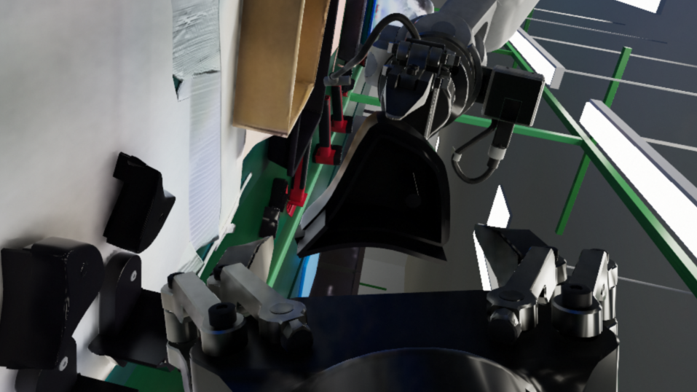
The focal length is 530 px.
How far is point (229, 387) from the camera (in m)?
0.10
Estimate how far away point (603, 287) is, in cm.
13.8
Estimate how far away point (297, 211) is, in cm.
152.0
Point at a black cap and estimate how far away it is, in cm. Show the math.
Position in the image: (154, 205)
Edge pixels: (123, 249), (150, 167)
Size in the image = sqrt((150 - 123)^2 + (249 - 167)^2) = 86 px
Actual size: about 6.4 cm
Depth = focal length * actual size / size in the image = 530 * 6.4 / 86 = 39.4 cm
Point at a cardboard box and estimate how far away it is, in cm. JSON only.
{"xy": [273, 51], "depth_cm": 61.7}
